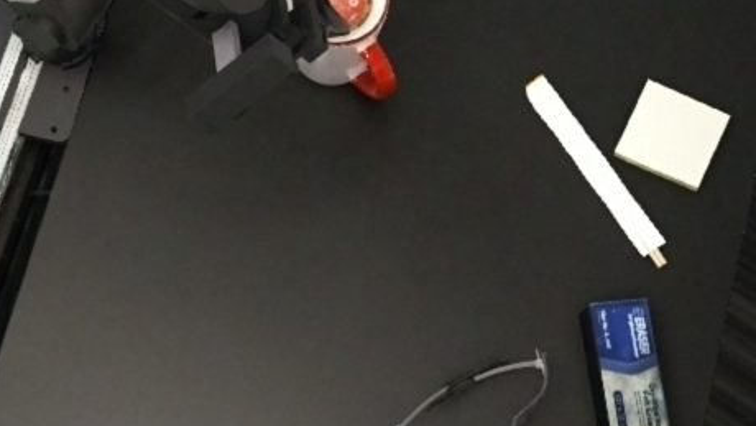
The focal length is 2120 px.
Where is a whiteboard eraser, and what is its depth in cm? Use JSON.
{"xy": [628, 333], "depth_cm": 180.3}
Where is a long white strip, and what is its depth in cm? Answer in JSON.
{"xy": [612, 186], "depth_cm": 187.5}
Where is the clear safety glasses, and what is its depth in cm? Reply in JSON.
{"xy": [528, 412], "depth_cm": 177.2}
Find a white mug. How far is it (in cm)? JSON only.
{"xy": [352, 53], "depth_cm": 183.9}
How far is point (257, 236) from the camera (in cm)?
186.7
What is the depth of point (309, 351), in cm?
182.9
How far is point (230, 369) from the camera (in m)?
1.82
